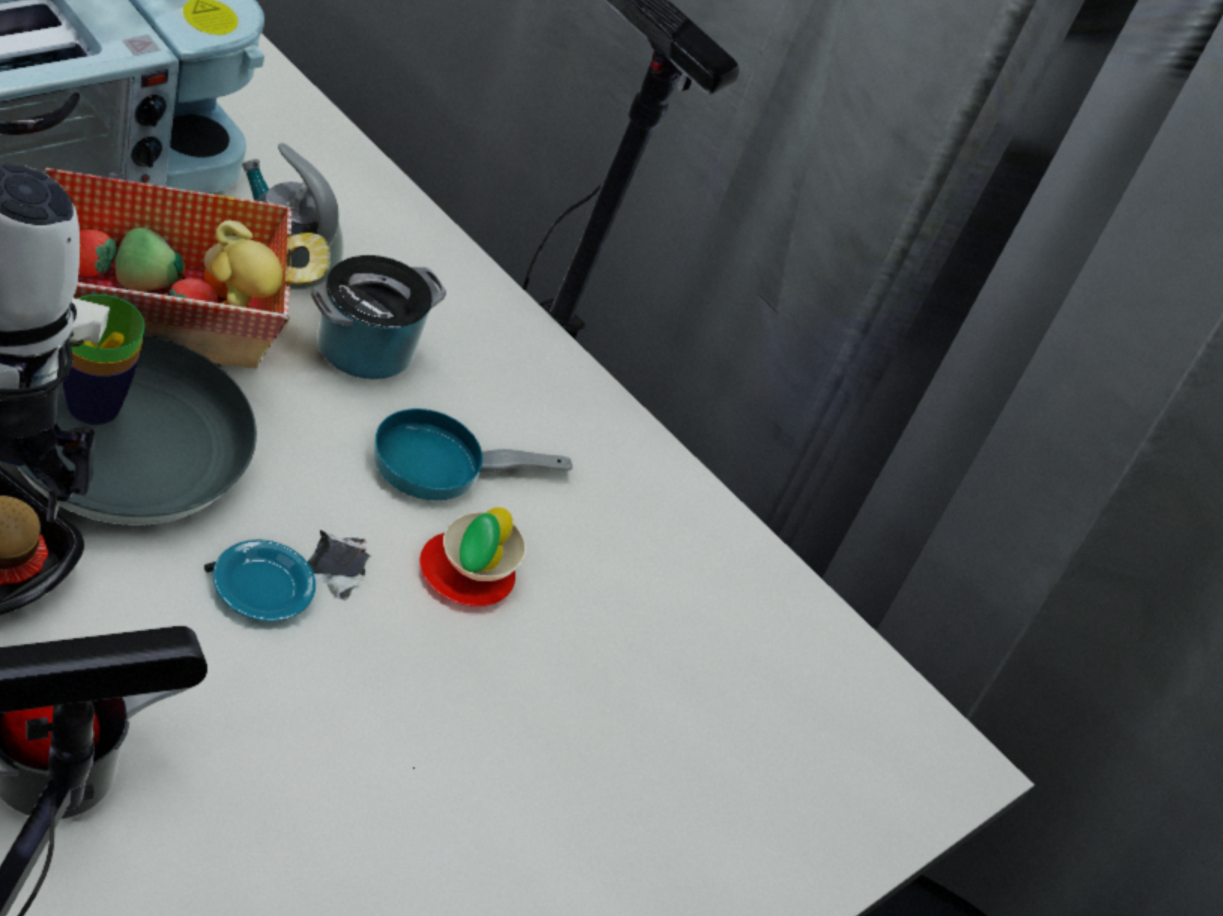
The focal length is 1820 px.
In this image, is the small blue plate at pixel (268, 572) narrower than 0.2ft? no
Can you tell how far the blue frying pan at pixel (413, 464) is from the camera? 6.2ft
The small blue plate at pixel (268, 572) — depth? 5.7ft
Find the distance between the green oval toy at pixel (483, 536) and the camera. 5.8ft
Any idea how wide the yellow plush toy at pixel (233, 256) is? 0.2ft
